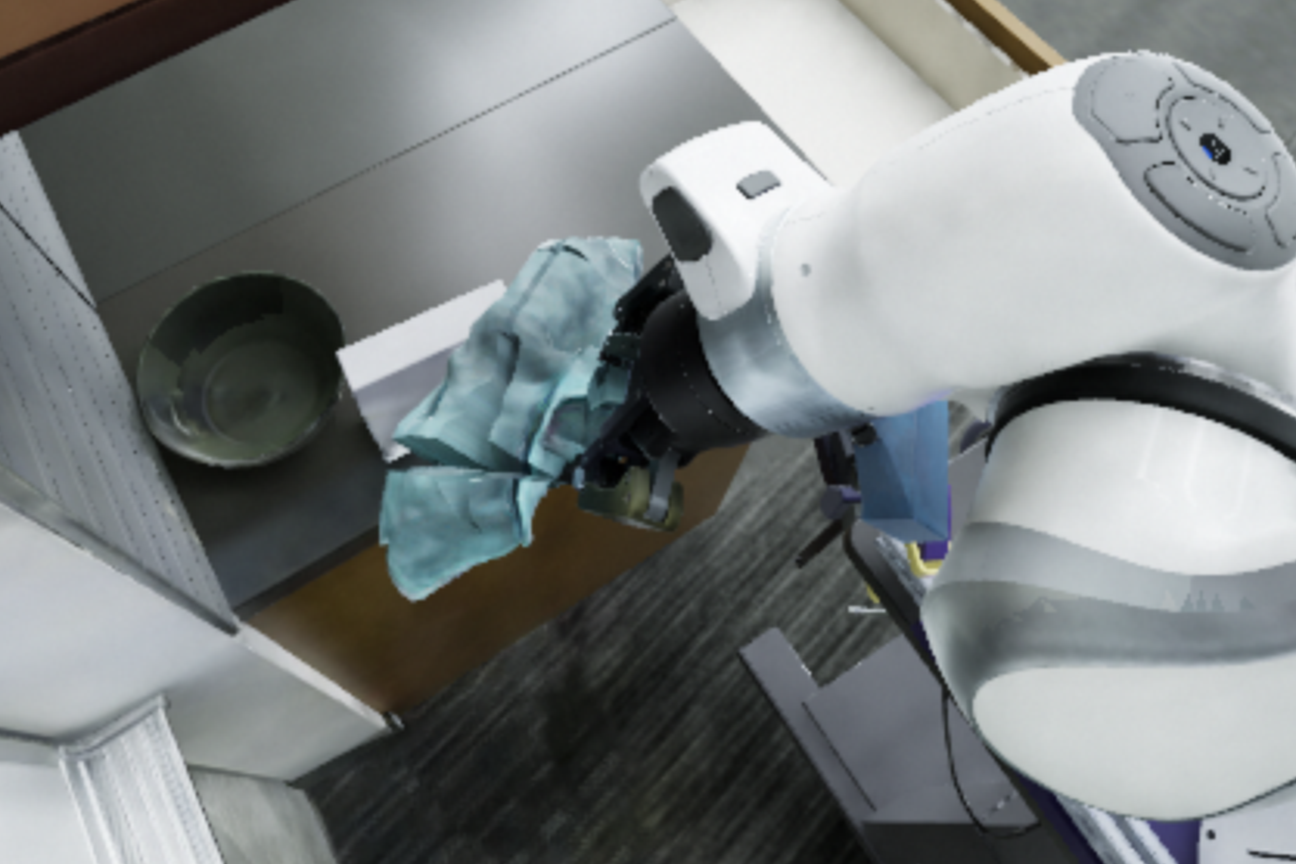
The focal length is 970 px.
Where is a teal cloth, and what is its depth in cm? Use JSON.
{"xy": [495, 439], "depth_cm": 50.1}
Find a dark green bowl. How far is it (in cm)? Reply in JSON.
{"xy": [200, 386], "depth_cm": 79.6}
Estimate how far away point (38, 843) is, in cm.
59.1
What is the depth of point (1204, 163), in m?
0.254
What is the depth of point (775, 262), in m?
0.350
